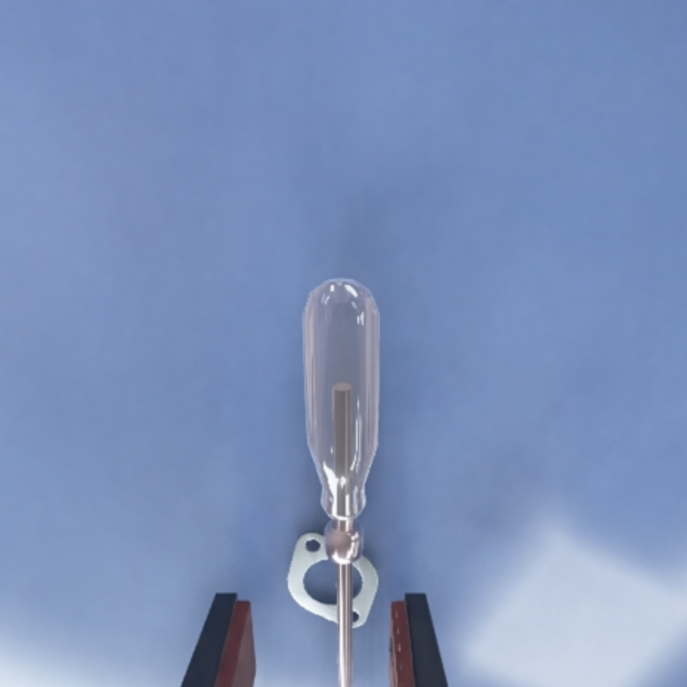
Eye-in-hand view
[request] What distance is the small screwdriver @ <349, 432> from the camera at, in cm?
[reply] 10.3 centimeters.
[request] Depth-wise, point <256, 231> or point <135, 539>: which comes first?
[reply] Point <256, 231>.
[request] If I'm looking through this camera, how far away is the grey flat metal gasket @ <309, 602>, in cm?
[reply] 13.3 centimeters.
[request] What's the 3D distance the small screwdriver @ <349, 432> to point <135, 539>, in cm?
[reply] 6.2 centimeters.
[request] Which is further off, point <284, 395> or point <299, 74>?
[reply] Point <284, 395>.
